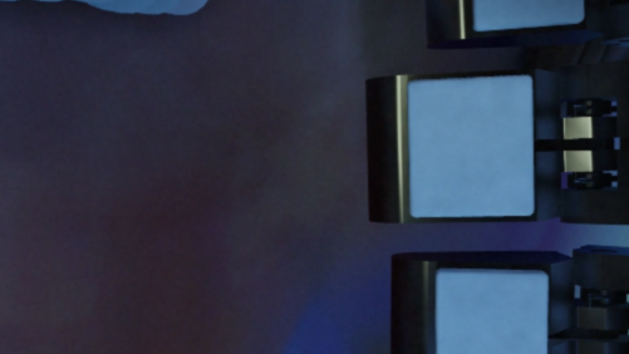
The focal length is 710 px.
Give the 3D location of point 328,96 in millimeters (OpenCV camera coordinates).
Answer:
(4, -23, 204)

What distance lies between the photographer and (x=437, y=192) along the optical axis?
0.443ft

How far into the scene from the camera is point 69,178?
17.3 centimetres

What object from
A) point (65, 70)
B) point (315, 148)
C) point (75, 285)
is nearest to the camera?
point (65, 70)

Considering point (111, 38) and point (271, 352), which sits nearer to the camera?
point (111, 38)

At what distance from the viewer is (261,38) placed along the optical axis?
0.186m

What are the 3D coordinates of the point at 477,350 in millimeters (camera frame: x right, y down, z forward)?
(30, 32, 130)

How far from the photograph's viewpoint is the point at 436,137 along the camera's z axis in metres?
0.135

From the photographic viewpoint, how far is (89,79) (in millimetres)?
167

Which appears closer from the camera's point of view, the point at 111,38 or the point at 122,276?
the point at 111,38

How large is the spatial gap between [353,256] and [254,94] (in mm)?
69

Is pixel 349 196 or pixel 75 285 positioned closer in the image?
pixel 75 285

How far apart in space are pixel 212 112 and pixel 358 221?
0.215ft

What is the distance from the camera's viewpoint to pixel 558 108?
0.142 meters

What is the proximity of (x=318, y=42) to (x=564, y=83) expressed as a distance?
7.4cm

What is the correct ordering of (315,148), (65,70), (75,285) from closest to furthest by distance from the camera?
(65,70)
(75,285)
(315,148)

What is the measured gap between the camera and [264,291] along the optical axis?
0.714ft

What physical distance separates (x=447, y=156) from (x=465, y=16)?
29 mm

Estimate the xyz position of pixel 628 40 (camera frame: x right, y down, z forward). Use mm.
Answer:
(66, -29, 153)

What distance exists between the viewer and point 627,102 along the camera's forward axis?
0.135 m

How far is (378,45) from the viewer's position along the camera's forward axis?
20.7cm

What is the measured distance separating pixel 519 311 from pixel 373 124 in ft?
0.147

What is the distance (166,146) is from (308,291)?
7.2 cm
